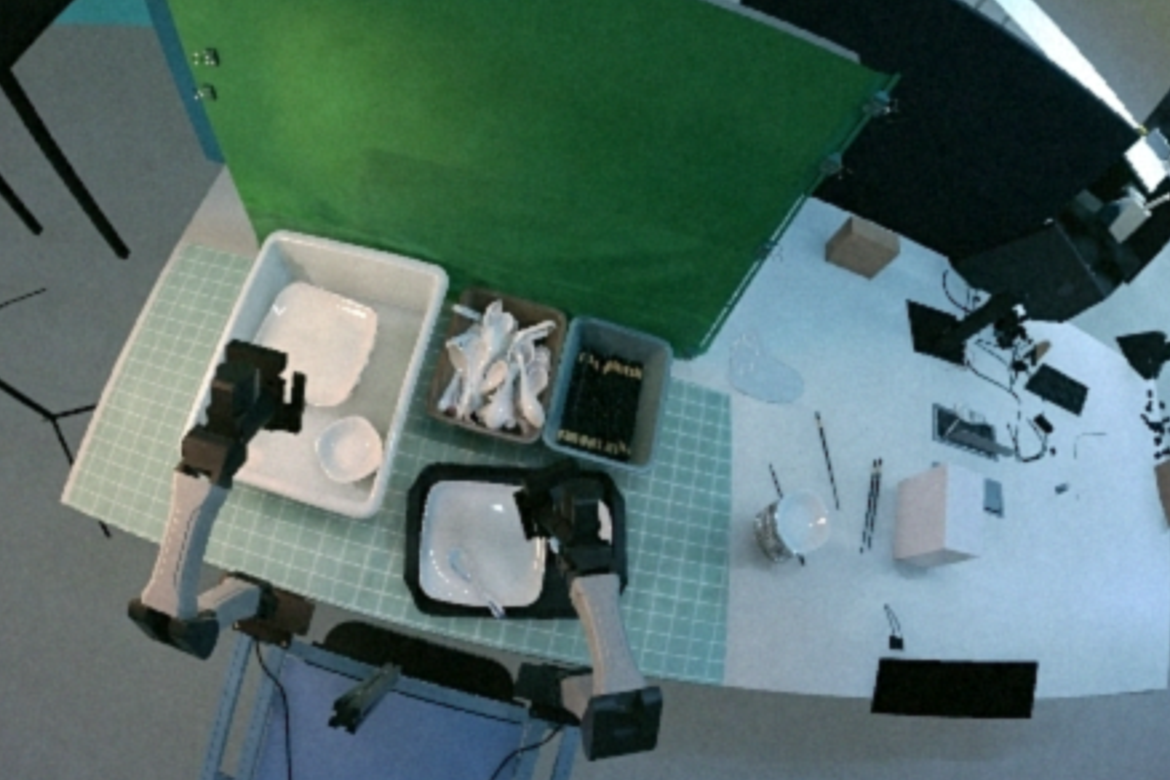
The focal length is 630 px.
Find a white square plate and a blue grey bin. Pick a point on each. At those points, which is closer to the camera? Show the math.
White square plate: pixel (463, 522), depth ~ 119.1 cm
Blue grey bin: pixel (586, 335), depth ~ 133.6 cm
Comparison: 119.1 < 133.6
Answer: white square plate
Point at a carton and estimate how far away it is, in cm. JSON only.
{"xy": [933, 506], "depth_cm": 119.4}
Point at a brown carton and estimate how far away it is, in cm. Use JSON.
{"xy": [861, 257], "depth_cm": 151.1}
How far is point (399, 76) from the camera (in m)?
0.813
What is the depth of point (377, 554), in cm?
115.9
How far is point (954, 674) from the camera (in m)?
1.184
